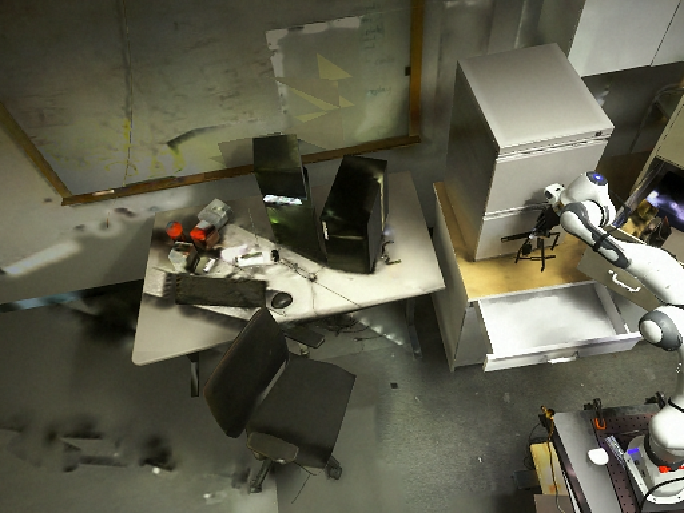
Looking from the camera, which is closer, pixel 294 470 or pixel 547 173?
pixel 547 173

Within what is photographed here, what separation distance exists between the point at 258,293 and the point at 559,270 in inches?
51.52

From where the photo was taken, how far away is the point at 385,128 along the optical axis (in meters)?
2.607

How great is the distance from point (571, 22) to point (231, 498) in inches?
102.66

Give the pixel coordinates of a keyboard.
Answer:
[250,293]

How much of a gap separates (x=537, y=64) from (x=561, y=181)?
1.401 feet

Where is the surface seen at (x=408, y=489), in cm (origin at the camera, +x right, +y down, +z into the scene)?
(32.4, 114.2, 259.4)

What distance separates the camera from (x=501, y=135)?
5.616ft

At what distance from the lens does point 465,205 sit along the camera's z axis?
7.202 feet

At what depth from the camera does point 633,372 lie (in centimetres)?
282.8

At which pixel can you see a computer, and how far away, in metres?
(360,217), 2.188 metres

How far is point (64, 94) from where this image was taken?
7.146 ft

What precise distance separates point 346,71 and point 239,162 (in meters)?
0.710

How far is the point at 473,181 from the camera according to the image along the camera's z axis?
6.639ft

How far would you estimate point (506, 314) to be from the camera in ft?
7.398

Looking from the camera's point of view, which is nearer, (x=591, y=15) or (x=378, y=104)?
(x=591, y=15)

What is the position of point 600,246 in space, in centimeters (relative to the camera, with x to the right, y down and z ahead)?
(77.3, -3.0, 158.4)

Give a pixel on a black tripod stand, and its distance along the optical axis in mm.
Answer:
[527,251], 1944 mm

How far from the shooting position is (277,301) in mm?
2380

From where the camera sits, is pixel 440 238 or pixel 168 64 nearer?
pixel 168 64

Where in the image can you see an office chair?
(290, 405)
